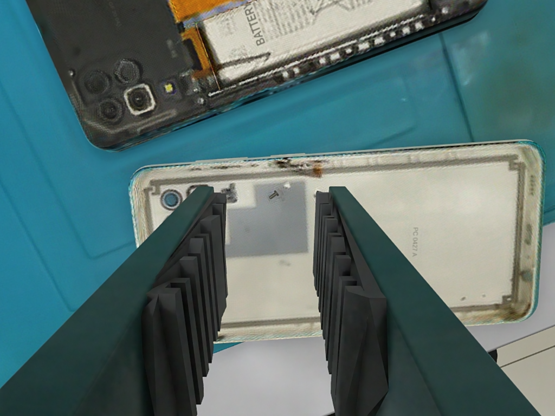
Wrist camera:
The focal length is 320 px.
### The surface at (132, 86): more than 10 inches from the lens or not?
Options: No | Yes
No

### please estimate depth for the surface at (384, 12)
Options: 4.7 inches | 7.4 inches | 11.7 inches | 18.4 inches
4.7 inches

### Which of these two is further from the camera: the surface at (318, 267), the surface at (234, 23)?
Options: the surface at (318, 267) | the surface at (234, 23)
the surface at (234, 23)

